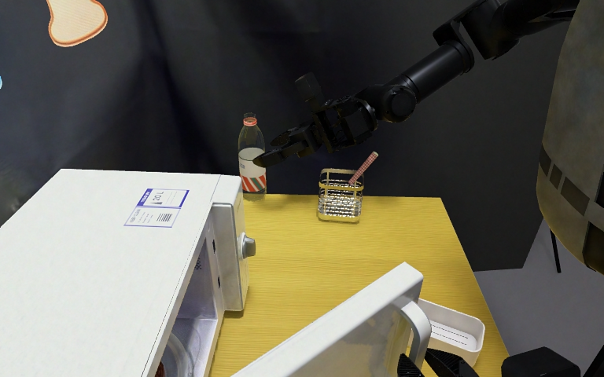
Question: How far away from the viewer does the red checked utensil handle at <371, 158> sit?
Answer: 0.956 m.

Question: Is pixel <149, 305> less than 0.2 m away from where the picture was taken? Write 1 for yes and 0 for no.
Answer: 0

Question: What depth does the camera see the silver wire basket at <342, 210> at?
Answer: 0.993 m.

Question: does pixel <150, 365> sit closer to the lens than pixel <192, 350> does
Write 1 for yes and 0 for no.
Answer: 1

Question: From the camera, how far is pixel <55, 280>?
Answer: 0.470 m.

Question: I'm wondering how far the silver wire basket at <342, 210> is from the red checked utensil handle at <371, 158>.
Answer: 0.143 m.

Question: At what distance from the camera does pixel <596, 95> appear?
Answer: 0.411 m.

